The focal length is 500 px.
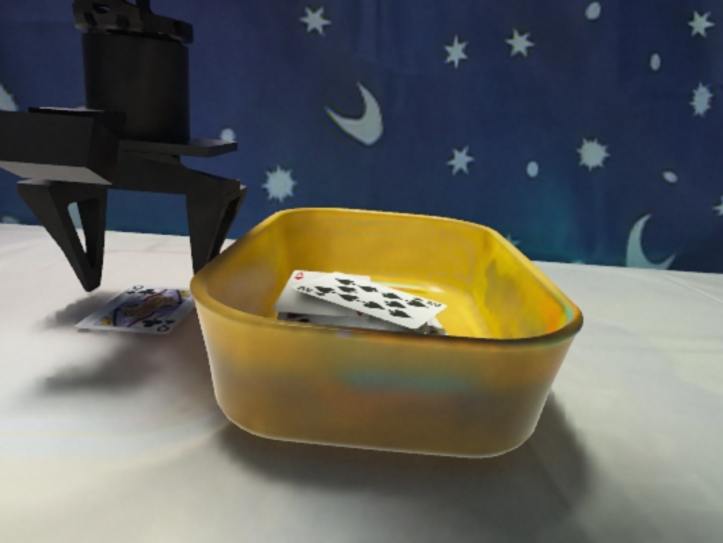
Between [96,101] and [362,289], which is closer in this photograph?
[96,101]

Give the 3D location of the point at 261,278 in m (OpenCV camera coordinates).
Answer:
(-0.062, 0.005, 0.313)

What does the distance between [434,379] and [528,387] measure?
0.121ft

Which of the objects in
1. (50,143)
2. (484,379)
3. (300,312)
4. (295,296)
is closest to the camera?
(484,379)

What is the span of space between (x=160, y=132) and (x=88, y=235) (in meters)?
0.10

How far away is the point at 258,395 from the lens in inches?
7.57

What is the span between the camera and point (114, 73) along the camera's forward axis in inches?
10.67

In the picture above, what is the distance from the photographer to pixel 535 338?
0.18 metres

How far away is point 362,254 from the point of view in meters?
0.42

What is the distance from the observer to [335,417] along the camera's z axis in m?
0.19

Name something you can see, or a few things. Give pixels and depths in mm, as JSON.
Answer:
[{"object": "queen playing card", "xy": [133, 312], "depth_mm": 329}, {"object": "yellow plastic tray", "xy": [490, 371], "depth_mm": 177}]

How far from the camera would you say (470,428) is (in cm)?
19.2

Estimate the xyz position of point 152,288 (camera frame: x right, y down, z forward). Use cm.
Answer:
(-15.6, 1.3, 37.7)

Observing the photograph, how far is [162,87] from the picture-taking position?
0.28 m

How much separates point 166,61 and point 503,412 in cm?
25.1

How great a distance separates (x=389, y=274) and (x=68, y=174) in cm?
25.2

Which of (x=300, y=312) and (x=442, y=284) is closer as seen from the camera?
(x=300, y=312)

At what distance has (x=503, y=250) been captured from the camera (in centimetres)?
33.0
